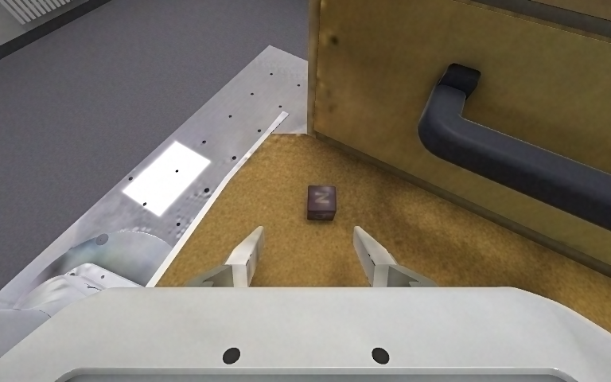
**The purple block at (324, 202) and the spot at (511, 372): distance?**
Approx. 19.1 centimetres.

**The spot at (357, 200) and the spot at (589, 304): distance?**
Approx. 25.4 centimetres.

**The spot at (551, 68) and the spot at (488, 358): distance?**
Approx. 18.0 centimetres.

